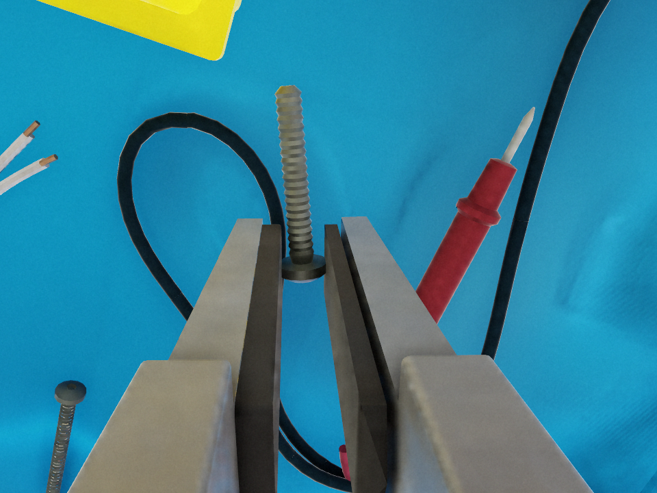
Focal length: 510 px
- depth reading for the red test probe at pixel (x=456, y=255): 11.4 cm
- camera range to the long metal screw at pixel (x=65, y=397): 12.8 cm
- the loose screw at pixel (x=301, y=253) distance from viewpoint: 7.8 cm
